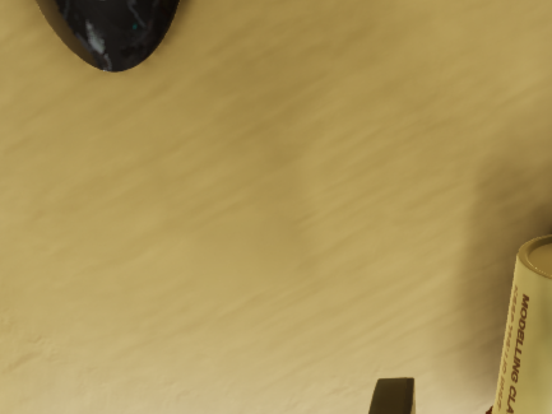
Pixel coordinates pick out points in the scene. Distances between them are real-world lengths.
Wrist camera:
1. Next, the distance between the spot at 418,372 and the spot at 159,250. Tell me briefly.
The distance is about 7.5 cm.
2. How far off is the spot at 474,89 from whoever took this picture? Tell me briefly.
Around 19.1 cm.
3. camera to the spot at 174,366 distance pls
Tell me briefly.
It's about 24.2 cm away.
